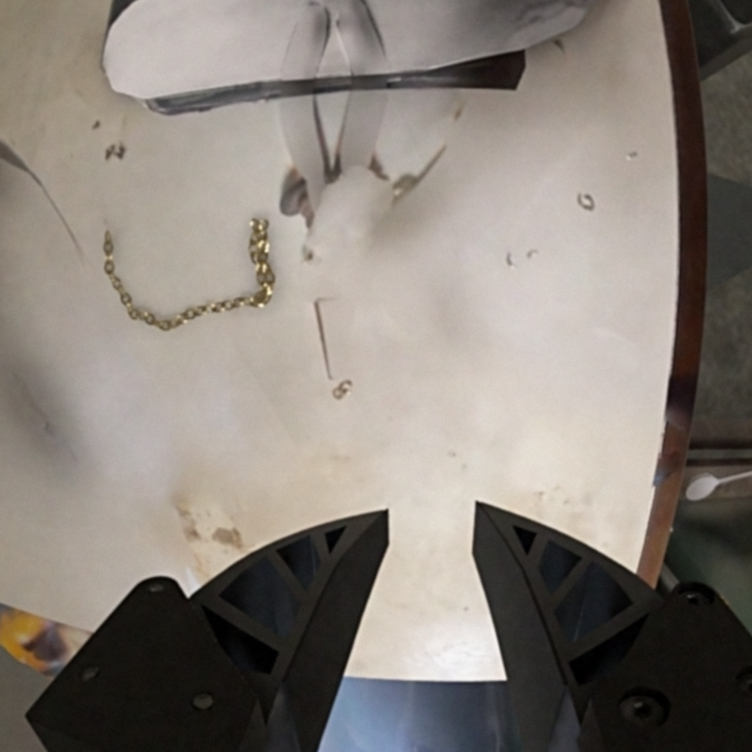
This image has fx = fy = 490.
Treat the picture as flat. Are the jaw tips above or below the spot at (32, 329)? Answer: below
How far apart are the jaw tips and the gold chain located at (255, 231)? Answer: 15.2 cm
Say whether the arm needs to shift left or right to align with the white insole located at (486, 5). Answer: right
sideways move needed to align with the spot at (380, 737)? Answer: left 2.4 cm
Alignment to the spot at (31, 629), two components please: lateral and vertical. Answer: left 35.6 cm; down 22.5 cm
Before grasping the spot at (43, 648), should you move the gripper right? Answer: no
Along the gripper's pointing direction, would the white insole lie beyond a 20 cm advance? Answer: no
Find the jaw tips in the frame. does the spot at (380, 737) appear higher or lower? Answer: lower
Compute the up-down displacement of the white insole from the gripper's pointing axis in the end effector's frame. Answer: up 19.4 cm
